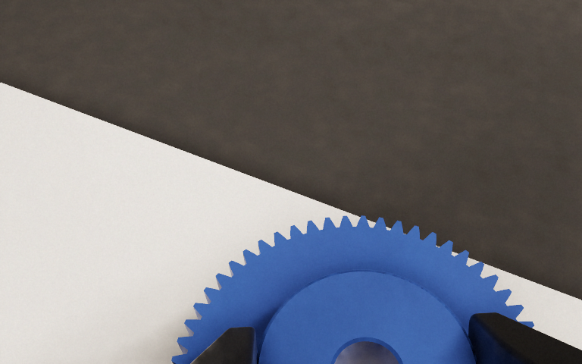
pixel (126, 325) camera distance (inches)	6.3
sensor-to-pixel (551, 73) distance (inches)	8.1
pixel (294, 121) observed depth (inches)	7.8
